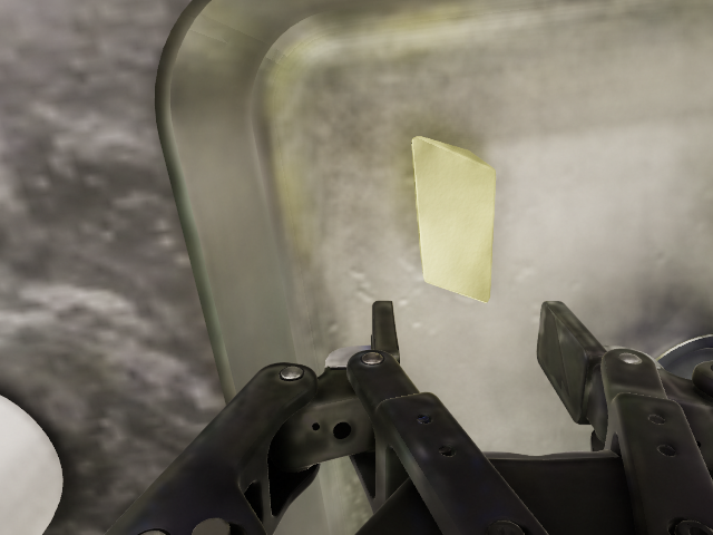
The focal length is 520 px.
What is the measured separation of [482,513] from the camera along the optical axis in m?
0.072

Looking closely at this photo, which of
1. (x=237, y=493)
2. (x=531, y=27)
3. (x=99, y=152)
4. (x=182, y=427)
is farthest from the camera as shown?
(x=531, y=27)

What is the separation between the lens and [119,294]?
168mm

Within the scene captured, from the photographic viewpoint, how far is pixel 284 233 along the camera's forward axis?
0.289 m

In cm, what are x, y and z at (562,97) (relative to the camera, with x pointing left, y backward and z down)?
(-11.1, -27.7, -9.2)

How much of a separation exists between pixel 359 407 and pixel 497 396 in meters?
0.250

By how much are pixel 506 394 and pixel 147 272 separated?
0.838 ft

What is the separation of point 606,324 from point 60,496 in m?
0.300

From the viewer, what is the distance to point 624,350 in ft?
0.404

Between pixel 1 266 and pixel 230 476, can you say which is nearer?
pixel 230 476

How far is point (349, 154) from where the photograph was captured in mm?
291

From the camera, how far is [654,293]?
31.7 centimetres

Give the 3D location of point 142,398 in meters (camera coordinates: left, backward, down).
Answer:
(0.073, -0.181, 0.045)

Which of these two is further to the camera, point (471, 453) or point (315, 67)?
point (315, 67)

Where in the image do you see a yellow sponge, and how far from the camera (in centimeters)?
(458, 186), 25.4 centimeters

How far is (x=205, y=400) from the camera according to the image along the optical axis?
18.1cm

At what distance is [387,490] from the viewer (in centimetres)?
9.9

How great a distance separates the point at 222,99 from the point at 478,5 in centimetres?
13.2
